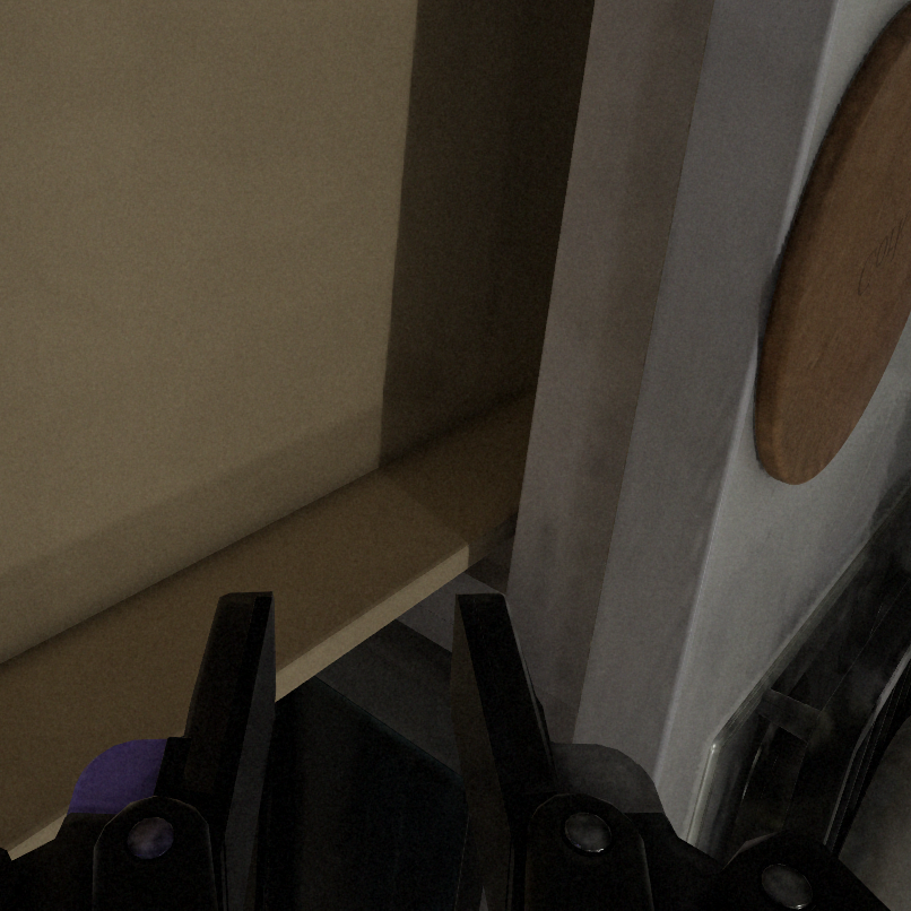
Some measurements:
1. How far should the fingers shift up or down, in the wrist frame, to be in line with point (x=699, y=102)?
up: 3.8 cm
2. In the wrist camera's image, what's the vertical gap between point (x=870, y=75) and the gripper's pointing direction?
up: 4.7 cm
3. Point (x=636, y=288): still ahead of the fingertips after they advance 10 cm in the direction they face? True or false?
true
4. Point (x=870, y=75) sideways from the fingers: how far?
right: 16.1 cm
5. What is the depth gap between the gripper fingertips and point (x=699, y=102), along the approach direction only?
approx. 20.3 cm
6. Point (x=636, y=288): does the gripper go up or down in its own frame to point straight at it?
down
